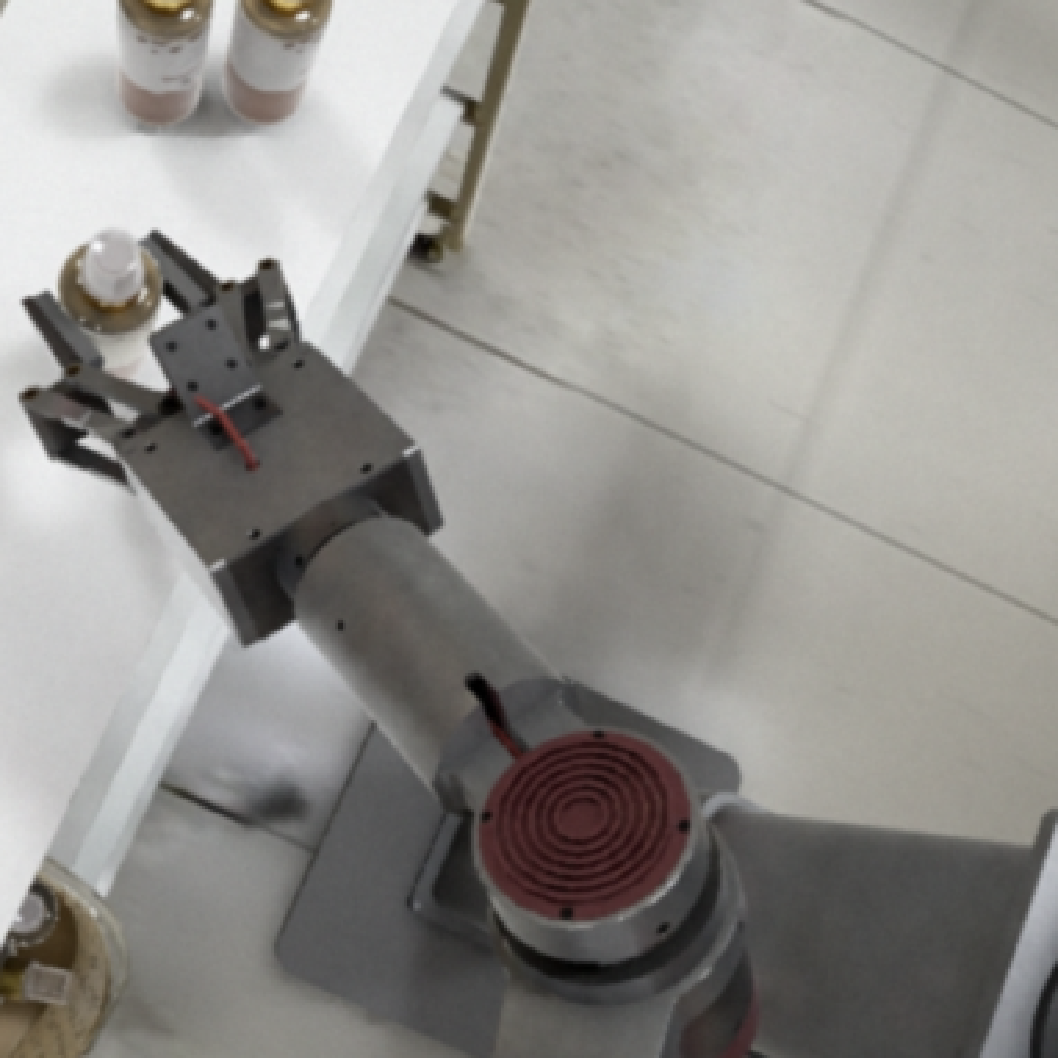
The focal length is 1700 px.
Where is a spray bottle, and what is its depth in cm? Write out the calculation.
Pixel: (173, 34)
Endpoints: (116, 36), (207, 46)
Apparent size = sqrt((207 - 116)^2 + (46 - 36)^2) = 92 px
Real size ≈ 4.0 cm
Depth = focal length * real size / apparent size = 1700 * 4.0 / 92 = 73.9 cm
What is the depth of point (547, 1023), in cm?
46.1
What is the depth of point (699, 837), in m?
0.448
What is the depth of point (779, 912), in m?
1.019
